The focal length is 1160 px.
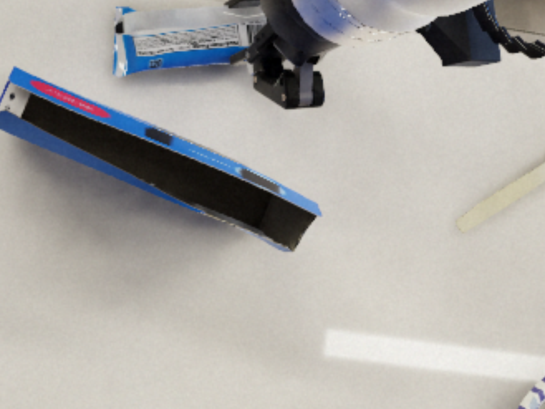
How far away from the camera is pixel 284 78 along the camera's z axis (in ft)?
2.443

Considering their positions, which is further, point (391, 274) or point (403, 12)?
point (391, 274)

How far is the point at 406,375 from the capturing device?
870 millimetres

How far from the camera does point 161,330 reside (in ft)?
2.748

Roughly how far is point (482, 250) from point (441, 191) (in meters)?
0.055

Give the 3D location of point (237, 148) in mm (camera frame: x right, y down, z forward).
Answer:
(-26, -41, 852)

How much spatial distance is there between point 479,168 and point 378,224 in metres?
0.090

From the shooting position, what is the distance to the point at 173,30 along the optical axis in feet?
2.699

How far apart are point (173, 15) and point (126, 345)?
0.238m

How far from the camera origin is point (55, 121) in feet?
2.714

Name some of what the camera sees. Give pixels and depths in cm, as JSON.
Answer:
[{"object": "blue snack box", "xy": [156, 173], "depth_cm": 83.9}, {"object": "wrapped snack bar", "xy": [192, 47], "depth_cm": 82.5}]

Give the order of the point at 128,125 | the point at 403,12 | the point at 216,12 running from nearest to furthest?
the point at 403,12, the point at 128,125, the point at 216,12

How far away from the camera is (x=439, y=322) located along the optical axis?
877 mm

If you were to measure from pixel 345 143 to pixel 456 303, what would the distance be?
14.7 centimetres

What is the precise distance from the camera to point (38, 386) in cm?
82.0

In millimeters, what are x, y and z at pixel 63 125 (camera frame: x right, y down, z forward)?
(-150, -57, 828)

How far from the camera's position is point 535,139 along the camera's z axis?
0.896m
